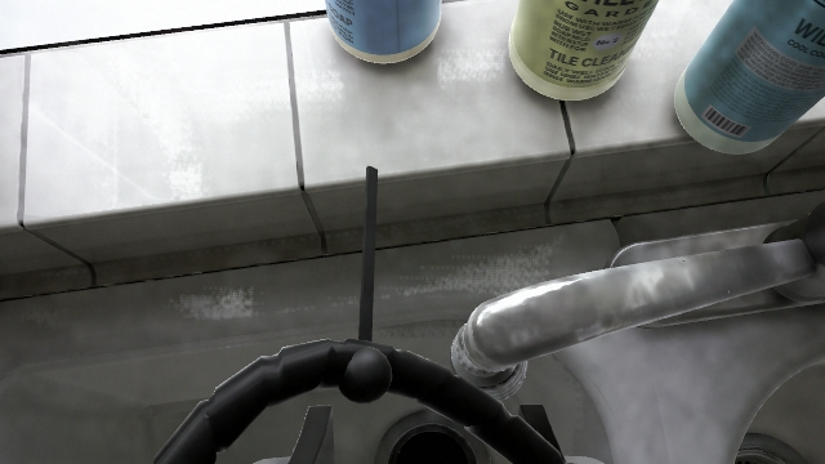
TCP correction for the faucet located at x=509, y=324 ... Right: 3.2 cm; up: 2.0 cm
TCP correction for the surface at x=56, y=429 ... Left: 27.2 cm; down: 14.7 cm
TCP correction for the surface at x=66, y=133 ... Left: 20.0 cm; up: 7.9 cm
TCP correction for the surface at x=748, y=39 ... Right: 14.6 cm; up: 12.5 cm
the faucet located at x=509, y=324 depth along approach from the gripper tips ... 3.9 cm
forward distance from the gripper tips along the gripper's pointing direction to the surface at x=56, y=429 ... 27.5 cm
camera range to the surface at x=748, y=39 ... 30.1 cm
